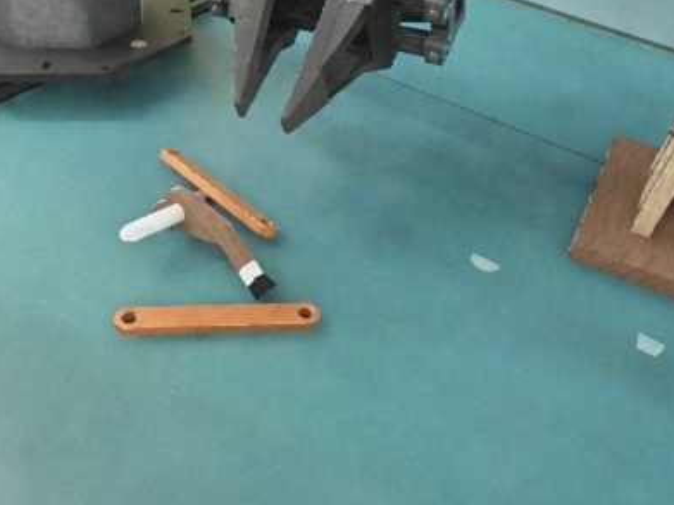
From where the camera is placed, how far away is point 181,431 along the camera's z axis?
0.293 m

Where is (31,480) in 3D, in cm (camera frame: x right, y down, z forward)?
(-12.6, 9.4, 26.5)

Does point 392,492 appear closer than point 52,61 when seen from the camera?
Yes

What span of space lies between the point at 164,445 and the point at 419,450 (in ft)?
0.373

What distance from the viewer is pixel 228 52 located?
56.3cm

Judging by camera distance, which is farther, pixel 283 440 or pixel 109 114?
pixel 109 114

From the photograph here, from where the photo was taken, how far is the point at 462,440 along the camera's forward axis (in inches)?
12.32

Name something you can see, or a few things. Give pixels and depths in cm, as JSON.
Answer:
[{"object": "link", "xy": [224, 323], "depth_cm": 33.5}]

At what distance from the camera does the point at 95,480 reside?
0.270m

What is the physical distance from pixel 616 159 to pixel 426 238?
0.537ft

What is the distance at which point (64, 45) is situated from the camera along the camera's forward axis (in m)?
0.470

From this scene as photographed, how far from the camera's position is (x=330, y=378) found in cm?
32.7

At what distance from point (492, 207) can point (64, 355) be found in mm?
280

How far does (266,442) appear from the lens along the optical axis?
29.6cm

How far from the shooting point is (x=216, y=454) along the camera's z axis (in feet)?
0.943

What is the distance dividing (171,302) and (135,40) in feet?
0.791

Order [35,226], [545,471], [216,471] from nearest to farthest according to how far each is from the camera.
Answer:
[216,471] < [545,471] < [35,226]

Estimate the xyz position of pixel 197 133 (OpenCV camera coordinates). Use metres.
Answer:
(-0.098, -0.084, 0.468)
